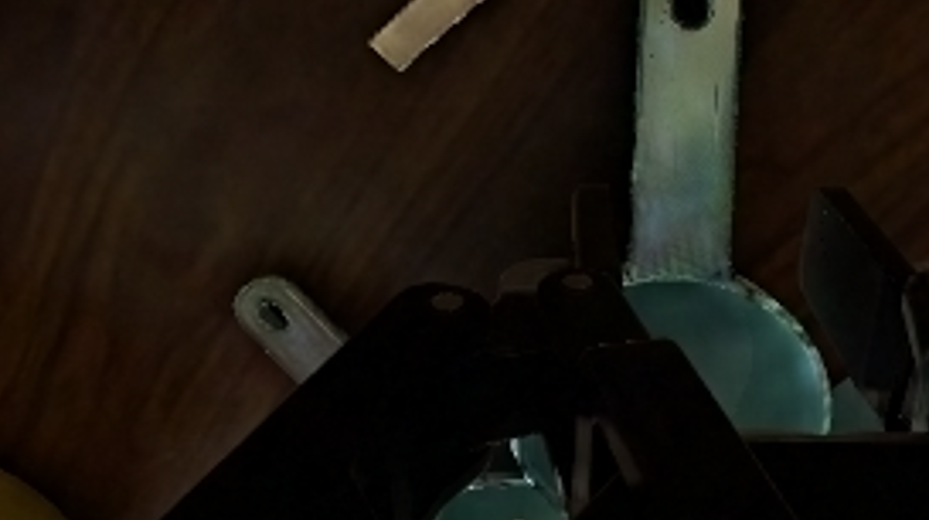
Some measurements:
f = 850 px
range to the point at column 474, row 124:
21.5 cm
jaw tip to the point at column 726, row 385 distance:
9.7 cm
side offset from the gripper to the point at column 474, row 124:
4.9 cm left
